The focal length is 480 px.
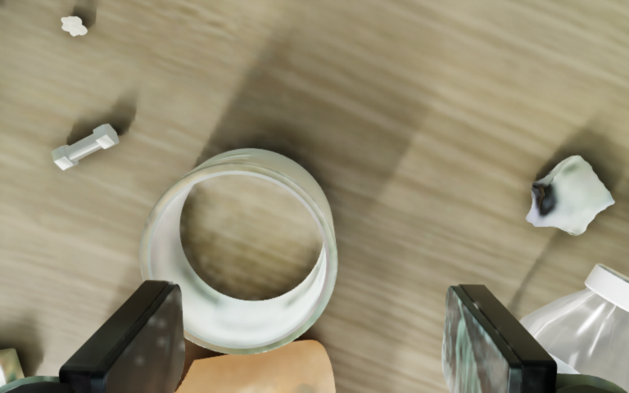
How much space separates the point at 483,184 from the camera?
0.246 meters

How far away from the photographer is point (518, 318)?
10.31 inches

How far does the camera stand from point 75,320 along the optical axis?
0.860ft

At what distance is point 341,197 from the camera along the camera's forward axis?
9.73 inches

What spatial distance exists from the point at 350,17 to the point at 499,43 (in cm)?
7.2

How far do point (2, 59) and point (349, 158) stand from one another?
0.174 meters

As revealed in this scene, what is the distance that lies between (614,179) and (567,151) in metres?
0.030

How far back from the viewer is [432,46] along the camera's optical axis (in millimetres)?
231

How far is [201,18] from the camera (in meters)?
0.228

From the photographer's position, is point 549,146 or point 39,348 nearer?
point 549,146

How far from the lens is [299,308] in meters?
0.228

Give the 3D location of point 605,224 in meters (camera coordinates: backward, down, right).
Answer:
(-0.250, 0.015, 0.150)

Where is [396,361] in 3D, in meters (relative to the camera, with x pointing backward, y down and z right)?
(-0.268, 0.091, 0.045)

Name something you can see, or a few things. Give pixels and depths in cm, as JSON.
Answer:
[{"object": "white scrap", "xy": [579, 187], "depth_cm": 23.4}]

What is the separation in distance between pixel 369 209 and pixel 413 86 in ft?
0.211

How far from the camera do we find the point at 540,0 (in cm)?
22.6

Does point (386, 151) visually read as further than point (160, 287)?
Yes

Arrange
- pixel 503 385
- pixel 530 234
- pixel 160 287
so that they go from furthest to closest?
pixel 530 234
pixel 160 287
pixel 503 385
